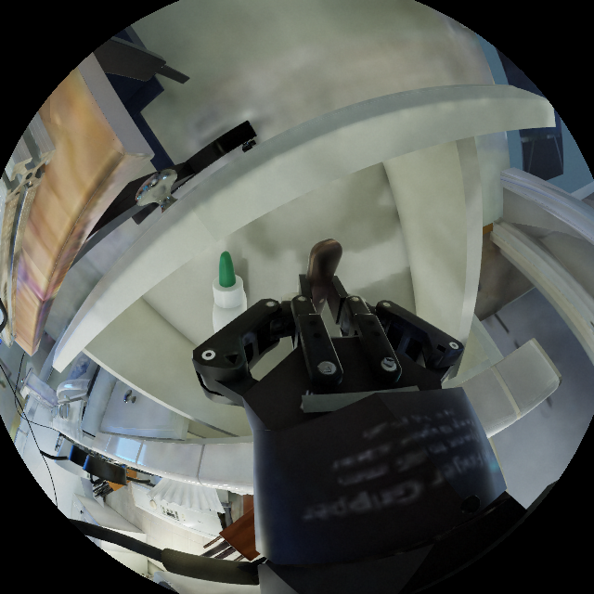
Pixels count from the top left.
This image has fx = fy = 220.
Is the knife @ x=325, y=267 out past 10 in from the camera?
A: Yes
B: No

B

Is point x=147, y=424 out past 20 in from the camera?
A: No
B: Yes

A

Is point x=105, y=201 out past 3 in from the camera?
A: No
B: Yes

B

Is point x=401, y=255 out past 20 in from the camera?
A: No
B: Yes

A

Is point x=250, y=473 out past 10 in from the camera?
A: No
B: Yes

A

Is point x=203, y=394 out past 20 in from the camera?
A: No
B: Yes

A

